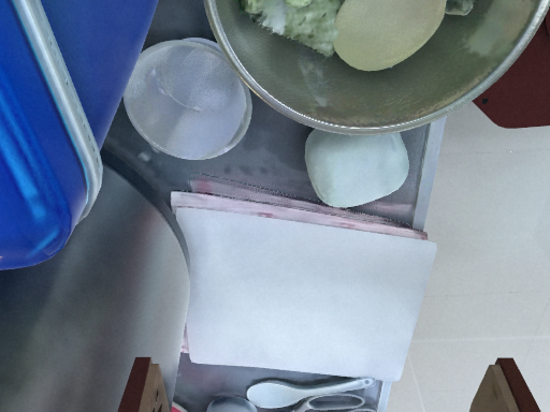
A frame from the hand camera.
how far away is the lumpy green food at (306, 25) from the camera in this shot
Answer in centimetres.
Roughly 36.3 cm
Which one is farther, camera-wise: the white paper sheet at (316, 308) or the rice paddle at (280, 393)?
The rice paddle
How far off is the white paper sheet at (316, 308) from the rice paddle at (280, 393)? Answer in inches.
Roughly 7.5 in
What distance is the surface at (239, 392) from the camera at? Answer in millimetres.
Roughly 718 mm
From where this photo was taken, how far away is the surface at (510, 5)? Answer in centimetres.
Roughly 33.0 cm
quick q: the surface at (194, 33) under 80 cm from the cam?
Yes
